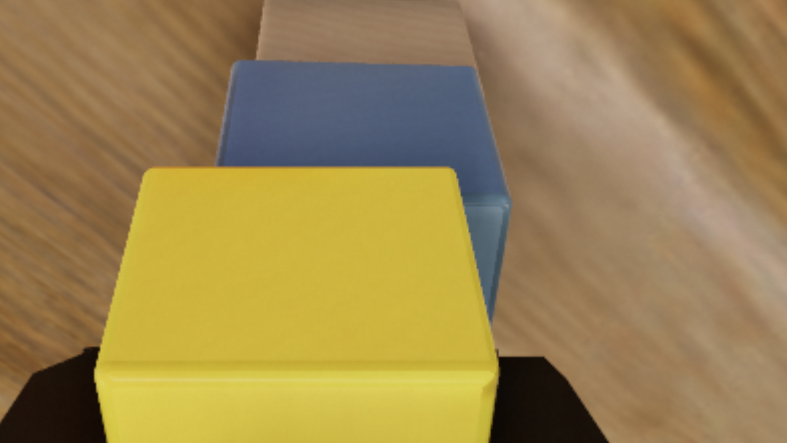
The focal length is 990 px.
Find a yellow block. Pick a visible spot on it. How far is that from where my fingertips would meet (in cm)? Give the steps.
Where the fingertips would meet: at (304, 426), depth ≈ 10.6 cm
Yellow block: at (297, 333), depth ≈ 7.4 cm
Forward = object depth − fingertip depth = 7.4 − 10.6 = -3.2 cm
Right of the fingertips ≈ 0.0 cm
Down from the fingertips ≈ -1.3 cm
Total distance = √(forward² + right² + down²) = √((-3.2)² + 0.0² + (-1.3)²) = 3.5 cm
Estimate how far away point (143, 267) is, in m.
0.081
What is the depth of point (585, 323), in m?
0.185
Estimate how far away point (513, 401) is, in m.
0.092
